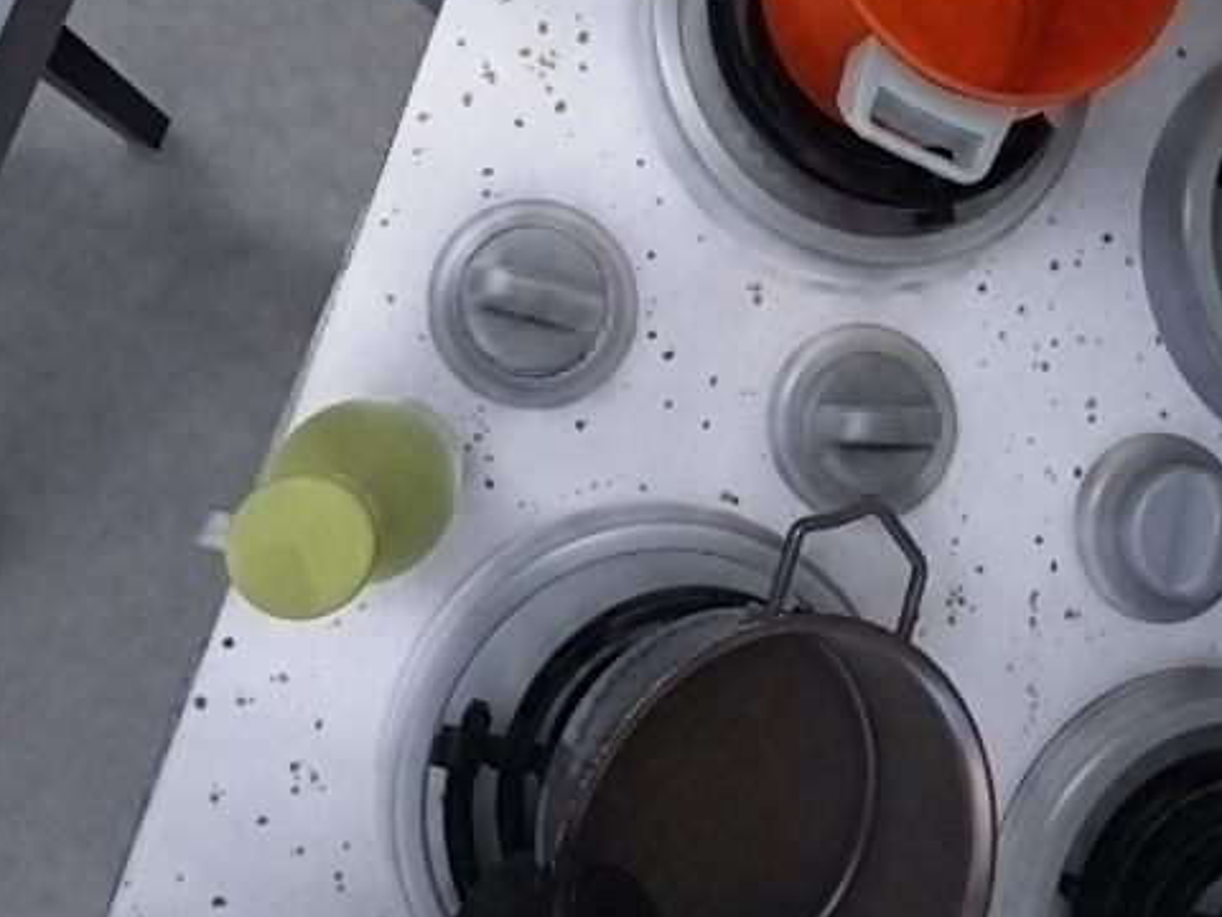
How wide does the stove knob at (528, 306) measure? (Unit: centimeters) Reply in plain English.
The stove knob at (528, 306) is roughly 3.7 cm across.
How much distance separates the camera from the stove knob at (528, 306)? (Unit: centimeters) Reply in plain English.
The stove knob at (528, 306) is at a depth of 17.9 cm.
